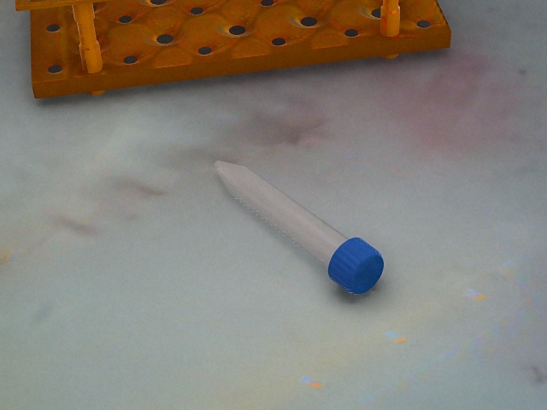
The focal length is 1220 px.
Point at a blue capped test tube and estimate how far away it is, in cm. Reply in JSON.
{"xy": [308, 232], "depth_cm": 52.1}
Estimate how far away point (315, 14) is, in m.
0.652
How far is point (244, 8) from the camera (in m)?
0.654
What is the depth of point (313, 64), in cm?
63.0
